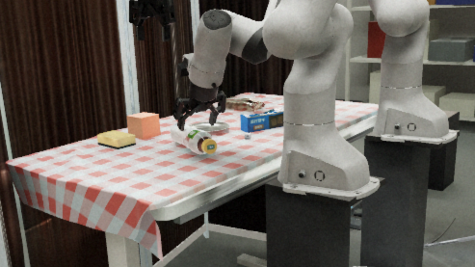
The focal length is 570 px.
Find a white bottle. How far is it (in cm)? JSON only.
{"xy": [190, 139], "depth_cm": 154.9}
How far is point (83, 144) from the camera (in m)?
1.730
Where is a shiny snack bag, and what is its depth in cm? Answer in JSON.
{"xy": [253, 104], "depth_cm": 204.7}
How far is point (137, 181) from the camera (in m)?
1.361
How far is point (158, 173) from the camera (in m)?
1.420
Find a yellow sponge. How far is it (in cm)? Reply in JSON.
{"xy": [126, 140], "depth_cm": 167.0}
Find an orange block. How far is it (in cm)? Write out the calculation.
Position in the image: (138, 126)
Edges: (128, 127), (159, 123)
Size in pixels = √((159 - 128)² + (127 - 123)²) = 31 px
Actual size ≈ 10.0 cm
Depth = focal length × actual size / size in pixels = 570 × 10.0 / 31 = 183.9 cm
